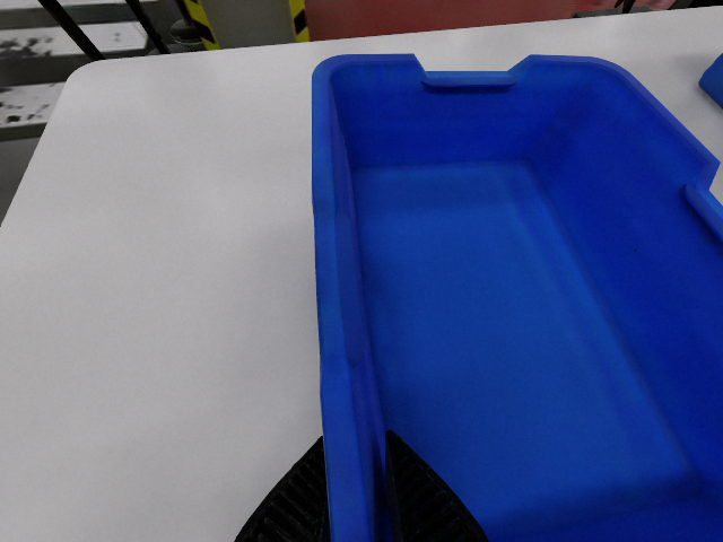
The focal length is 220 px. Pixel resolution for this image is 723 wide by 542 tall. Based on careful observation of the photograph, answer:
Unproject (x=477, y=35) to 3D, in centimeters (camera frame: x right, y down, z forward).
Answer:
(17.1, -34.7, 33.0)

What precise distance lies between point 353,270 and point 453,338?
0.10 m

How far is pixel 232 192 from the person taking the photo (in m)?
0.21

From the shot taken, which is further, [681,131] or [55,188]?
[55,188]

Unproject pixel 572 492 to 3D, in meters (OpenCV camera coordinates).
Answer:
(0.123, 0.130, 0.131)

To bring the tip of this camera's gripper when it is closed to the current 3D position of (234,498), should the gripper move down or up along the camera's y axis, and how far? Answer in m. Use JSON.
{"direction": "down", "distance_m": 0.050}

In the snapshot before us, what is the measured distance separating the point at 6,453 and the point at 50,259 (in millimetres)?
137

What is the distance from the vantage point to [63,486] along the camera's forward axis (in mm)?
132

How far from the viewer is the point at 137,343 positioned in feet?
0.53

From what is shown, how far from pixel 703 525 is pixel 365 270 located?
0.742 ft

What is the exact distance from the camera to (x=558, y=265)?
18.8 cm

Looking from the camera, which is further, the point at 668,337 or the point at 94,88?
the point at 94,88

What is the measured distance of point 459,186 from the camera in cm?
21.5

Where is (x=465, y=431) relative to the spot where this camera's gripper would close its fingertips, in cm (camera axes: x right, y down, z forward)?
(6.5, 1.7, 3.8)

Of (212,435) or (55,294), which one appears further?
(55,294)

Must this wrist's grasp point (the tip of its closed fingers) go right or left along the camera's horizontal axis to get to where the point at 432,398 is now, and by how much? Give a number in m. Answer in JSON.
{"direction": "right", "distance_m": 0.046}

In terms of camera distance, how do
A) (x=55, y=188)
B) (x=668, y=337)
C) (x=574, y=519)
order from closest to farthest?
(x=574, y=519) < (x=668, y=337) < (x=55, y=188)

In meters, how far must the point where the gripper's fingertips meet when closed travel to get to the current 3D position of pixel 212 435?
0.10

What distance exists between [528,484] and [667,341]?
0.13m

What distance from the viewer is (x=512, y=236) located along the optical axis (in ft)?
0.65

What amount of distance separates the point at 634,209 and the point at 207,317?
1.056 ft

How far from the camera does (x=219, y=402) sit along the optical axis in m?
0.15

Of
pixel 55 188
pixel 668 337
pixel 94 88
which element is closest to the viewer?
pixel 668 337

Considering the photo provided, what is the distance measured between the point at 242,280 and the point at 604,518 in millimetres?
271

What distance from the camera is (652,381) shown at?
0.499 feet

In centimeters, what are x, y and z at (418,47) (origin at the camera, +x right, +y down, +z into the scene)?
(8.0, -31.4, 31.5)

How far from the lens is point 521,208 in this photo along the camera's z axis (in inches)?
8.24
